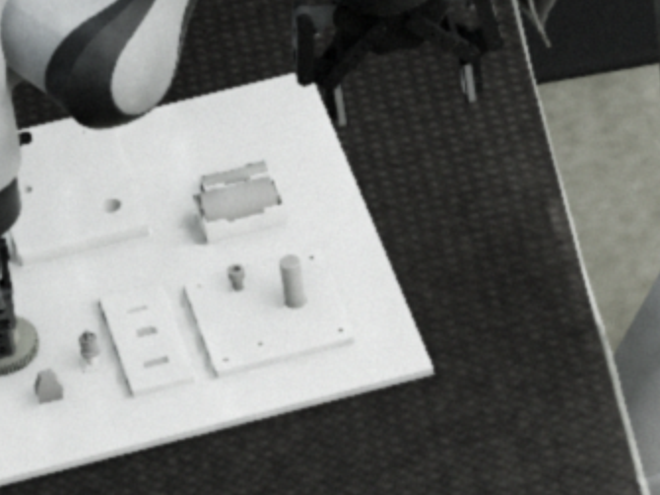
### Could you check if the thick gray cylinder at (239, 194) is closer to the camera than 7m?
yep

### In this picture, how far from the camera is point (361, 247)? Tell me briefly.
The depth is 4.47m.

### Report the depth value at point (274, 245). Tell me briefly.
Estimated at 4.48m.

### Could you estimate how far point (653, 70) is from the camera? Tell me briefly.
Maybe 5.86m.

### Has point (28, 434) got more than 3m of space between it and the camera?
yep

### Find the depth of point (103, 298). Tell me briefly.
Estimated at 4.45m.

